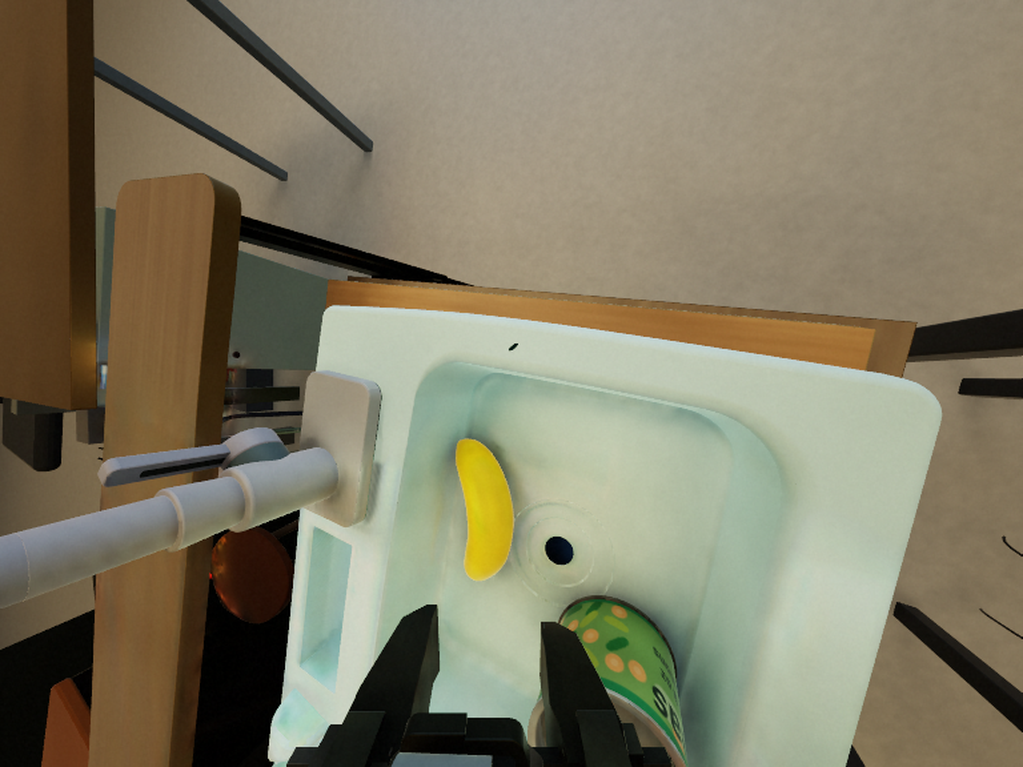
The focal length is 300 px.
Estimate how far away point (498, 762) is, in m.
0.05
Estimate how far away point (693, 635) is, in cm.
16.1
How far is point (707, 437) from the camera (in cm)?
15.9
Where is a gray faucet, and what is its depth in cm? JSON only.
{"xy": [188, 511], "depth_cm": 11.1}
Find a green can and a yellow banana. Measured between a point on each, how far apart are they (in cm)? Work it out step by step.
Green can: at (633, 638), depth ~ 15.2 cm
Yellow banana: at (481, 539), depth ~ 17.5 cm
Offset in the image plane ~ 8.6 cm
Depth offset = 17.5 - 15.2 = 2.3 cm
Straight-line distance = sqrt(offset in the image plane**2 + depth offset**2) = sqrt(8.6**2 + 2.3**2) = 8.9 cm
